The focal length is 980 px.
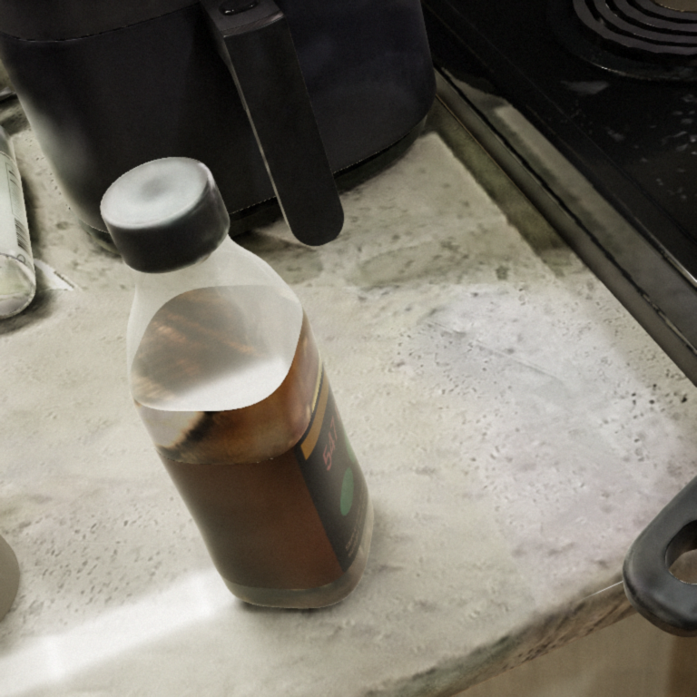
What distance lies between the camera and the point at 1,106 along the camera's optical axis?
31.67 inches

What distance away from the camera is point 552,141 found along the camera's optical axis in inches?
21.42

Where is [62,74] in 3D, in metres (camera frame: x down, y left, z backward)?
(-0.150, 0.157, -0.538)

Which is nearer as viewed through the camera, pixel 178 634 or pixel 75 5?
pixel 178 634

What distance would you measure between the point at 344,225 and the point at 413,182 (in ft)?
0.184

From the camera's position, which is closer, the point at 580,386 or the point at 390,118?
the point at 580,386

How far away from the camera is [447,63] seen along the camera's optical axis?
658 mm

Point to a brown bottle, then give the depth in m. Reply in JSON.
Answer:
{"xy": [277, 523], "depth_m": 0.388}

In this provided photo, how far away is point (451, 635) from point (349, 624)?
0.148 ft

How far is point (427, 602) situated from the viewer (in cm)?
43.3

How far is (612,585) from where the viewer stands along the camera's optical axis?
426 mm

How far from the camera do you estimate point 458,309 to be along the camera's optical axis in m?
0.551

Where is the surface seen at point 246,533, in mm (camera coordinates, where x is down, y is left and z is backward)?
(75, 41, -396)

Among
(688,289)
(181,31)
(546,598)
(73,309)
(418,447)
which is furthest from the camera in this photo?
(73,309)

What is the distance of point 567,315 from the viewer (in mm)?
532

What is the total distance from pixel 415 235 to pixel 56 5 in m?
0.239

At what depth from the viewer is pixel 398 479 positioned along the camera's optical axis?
0.480 meters

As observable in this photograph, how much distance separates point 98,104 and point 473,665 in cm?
35.7
